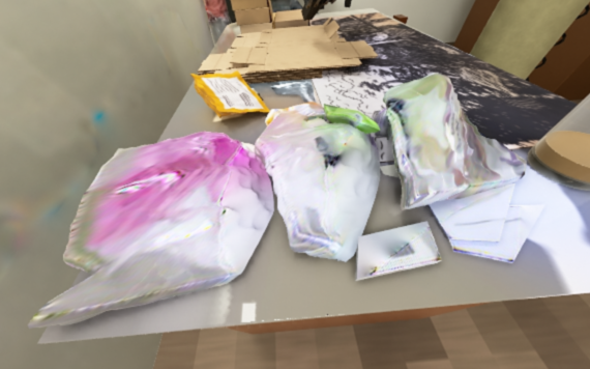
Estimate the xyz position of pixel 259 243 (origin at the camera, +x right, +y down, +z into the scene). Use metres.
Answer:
(-0.038, 0.059, 0.203)

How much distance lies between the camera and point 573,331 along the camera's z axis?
2.420 feet

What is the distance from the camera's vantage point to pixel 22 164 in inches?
14.35

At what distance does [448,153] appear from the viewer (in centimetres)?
21.0

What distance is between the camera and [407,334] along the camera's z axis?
738mm

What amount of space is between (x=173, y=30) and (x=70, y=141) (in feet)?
2.884

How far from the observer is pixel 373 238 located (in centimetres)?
19.4

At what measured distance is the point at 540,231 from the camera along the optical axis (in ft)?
0.668

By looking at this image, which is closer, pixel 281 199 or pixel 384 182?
pixel 281 199

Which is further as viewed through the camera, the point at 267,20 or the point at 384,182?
the point at 267,20

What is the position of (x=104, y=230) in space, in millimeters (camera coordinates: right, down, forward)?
(-175, 41, 171)

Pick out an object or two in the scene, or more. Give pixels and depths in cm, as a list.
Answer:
- small white packet [373, 257]: 18.4 cm
- brown flat cardboard blank [296, 39]: 54.8 cm
- crumpled bag [437, 159]: 20.4 cm
- white paper sheets [511, 235]: 19.9 cm
- yellow package [233, 95]: 31.9 cm

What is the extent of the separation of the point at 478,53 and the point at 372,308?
76.7 cm

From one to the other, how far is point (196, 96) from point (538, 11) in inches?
31.42

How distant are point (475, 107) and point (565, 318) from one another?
98.3cm

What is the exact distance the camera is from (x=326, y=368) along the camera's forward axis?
2.250ft

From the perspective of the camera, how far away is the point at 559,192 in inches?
9.09
